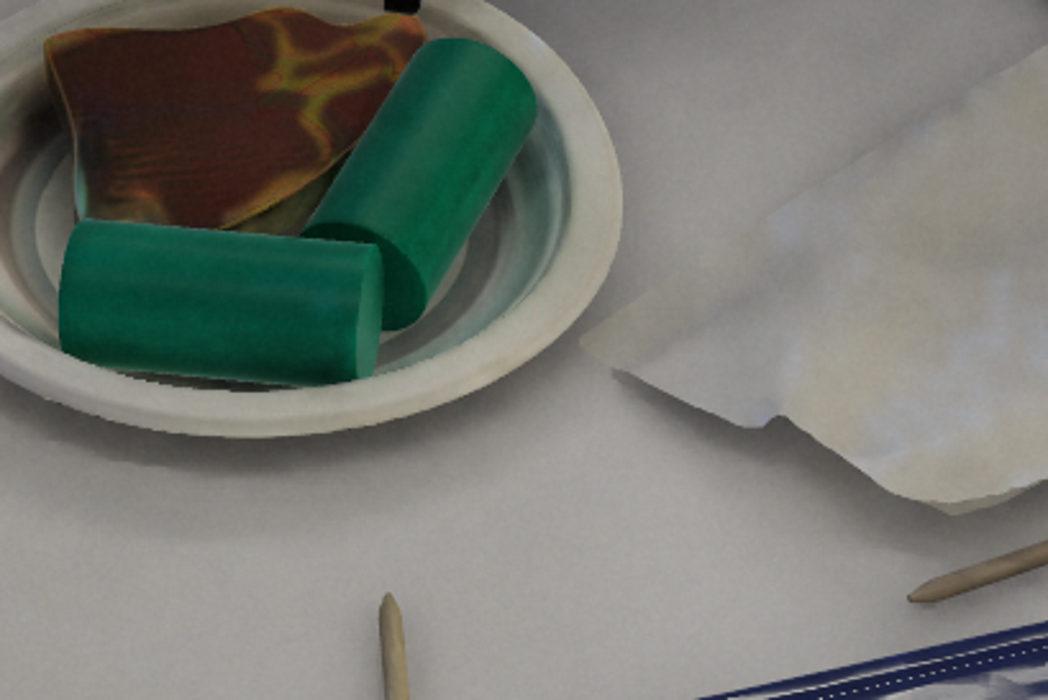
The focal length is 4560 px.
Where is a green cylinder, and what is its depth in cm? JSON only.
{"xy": [331, 321], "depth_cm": 88.4}
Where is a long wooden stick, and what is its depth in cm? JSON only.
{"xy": [985, 578], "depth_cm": 86.9}
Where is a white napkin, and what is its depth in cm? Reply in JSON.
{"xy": [980, 367], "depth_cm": 90.5}
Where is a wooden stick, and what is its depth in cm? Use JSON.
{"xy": [395, 642], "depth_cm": 85.4}
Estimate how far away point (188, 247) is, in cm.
89.4
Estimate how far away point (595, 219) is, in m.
0.926
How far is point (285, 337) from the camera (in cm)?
88.7
